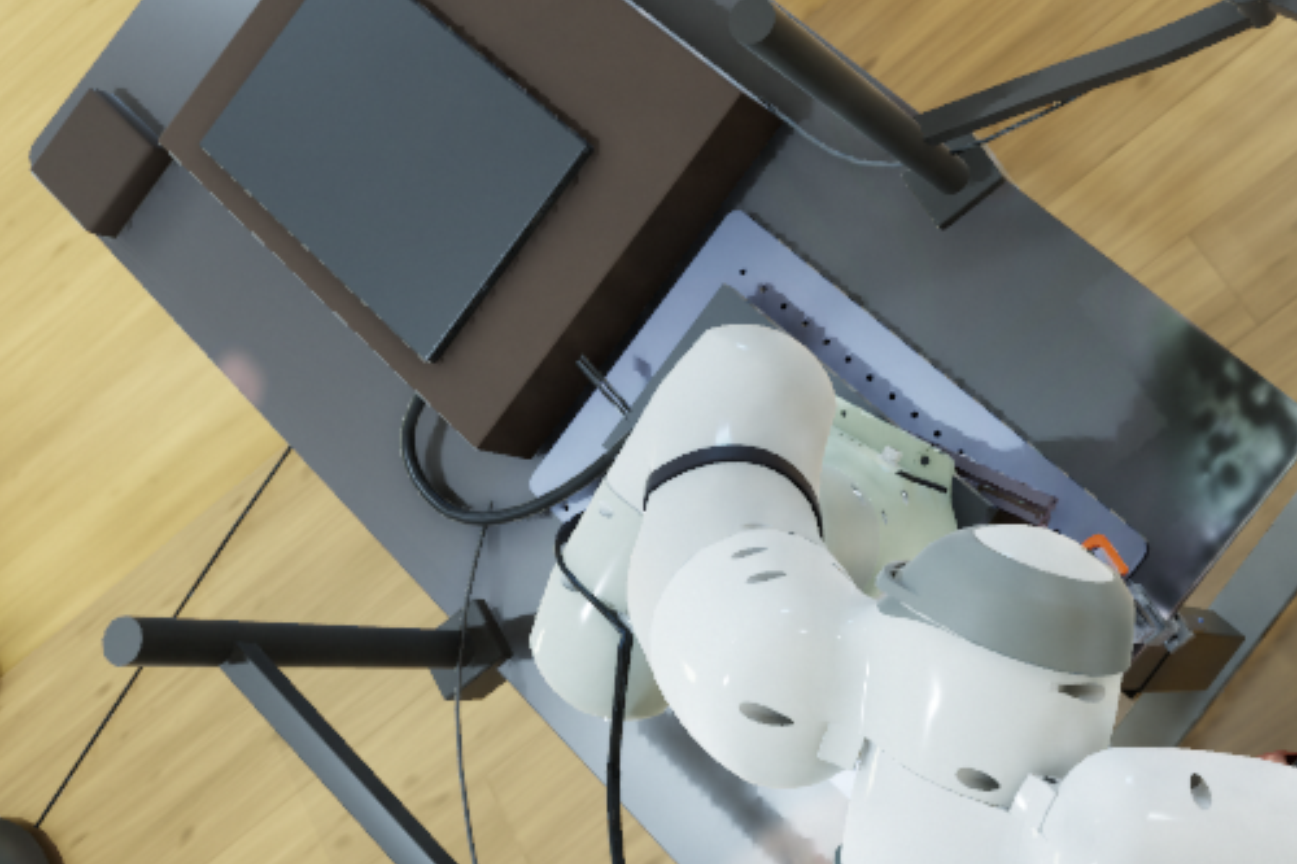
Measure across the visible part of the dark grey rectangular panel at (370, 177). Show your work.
Physical size ≈ 23.1 cm
Edge pixels: (310, 251), (477, 49)
Size in the image = √((477 − 310)² + (251 − 49)²) = 262 px
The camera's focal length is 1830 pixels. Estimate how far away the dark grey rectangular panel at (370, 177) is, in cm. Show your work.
Distance = focal length × physical size ÷ size in the image = 1830 × 23.1 ÷ 262 = 161.3 cm
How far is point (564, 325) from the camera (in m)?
1.527
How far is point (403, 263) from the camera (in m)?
1.575
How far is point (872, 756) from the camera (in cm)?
83.5
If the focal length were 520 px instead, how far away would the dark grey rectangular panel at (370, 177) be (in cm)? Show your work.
Distance = focal length × physical size ÷ size in the image = 520 × 23.1 ÷ 262 = 45.8 cm
